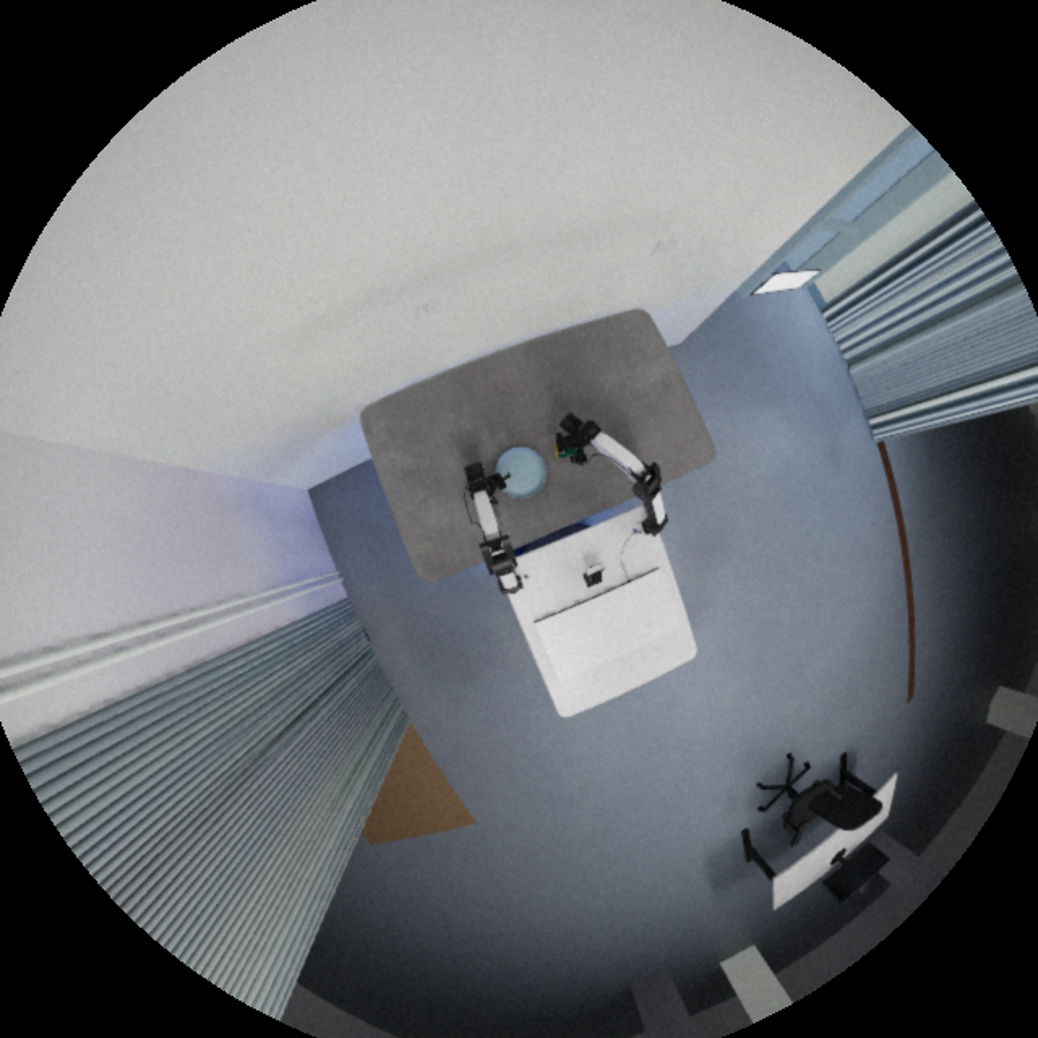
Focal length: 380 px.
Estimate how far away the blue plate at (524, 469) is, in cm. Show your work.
Real span ~ 19.4 cm
Edges: (510, 449), (532, 494)
Span in pixels = sqrt((532 - 510)**2 + (494 - 449)**2) = 50 px
Distance from the camera = focal length * real span / span in pixels = 380 * 19.4 / 50 = 147.4 cm
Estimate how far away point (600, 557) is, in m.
1.49
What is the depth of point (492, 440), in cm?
147.5
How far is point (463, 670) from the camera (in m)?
2.20
